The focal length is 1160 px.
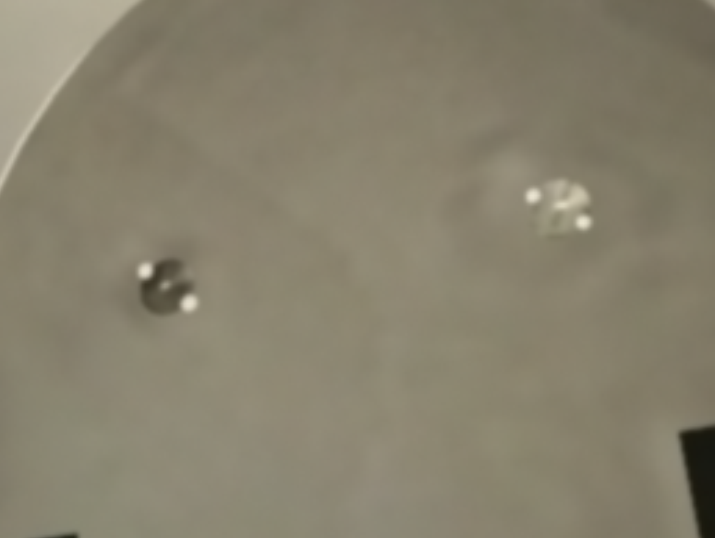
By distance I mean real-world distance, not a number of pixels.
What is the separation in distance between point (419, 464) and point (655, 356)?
0.131 feet

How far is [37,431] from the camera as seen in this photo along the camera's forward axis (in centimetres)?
20.4

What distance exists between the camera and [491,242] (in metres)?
0.187

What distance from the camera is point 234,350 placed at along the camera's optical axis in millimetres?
196

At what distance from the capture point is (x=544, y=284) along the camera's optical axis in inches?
7.15

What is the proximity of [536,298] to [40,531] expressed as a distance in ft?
0.299

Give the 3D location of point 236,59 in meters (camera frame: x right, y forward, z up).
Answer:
(-0.021, 0.217, 0.038)

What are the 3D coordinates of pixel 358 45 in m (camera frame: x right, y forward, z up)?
(0.001, 0.209, 0.039)

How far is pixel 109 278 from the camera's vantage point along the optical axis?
0.210 m

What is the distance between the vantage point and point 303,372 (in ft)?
0.625

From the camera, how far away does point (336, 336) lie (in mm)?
191

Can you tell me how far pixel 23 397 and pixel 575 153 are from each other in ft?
0.341

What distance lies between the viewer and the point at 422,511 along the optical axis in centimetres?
17.5

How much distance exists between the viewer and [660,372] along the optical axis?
0.558 feet

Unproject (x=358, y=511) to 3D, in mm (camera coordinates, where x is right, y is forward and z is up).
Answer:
(0, 179, -38)
